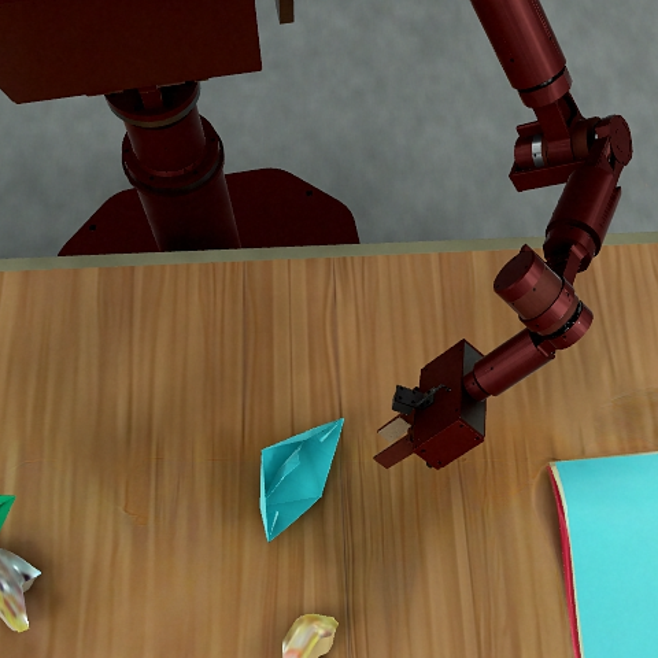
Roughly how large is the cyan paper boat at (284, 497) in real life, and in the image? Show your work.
Physical size ≈ 14.7 cm
Edges: (271, 540), (304, 431)
Size in pixels = √((304 − 271)² + (540 − 431)²) = 114 px
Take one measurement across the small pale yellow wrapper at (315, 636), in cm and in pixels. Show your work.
Physical size ≈ 5.8 cm
Edges: (285, 636), (334, 636)
Size in pixels = 334 − 285 = 49 px
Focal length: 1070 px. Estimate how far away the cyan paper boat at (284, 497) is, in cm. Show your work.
Depth = focal length × physical size / size in pixels = 1070 × 14.7 / 114 = 138.0 cm
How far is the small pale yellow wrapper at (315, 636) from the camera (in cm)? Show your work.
Depth = focal length × physical size / size in pixels = 1070 × 5.8 / 49 = 126.7 cm
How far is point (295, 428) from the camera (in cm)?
142.9
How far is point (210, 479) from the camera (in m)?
1.389
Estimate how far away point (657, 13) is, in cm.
268.3
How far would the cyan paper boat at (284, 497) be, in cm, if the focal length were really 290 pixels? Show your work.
Depth = focal length × physical size / size in pixels = 290 × 14.7 / 114 = 37.4 cm
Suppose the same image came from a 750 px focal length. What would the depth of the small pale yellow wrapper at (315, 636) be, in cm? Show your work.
Depth = focal length × physical size / size in pixels = 750 × 5.8 / 49 = 88.8 cm
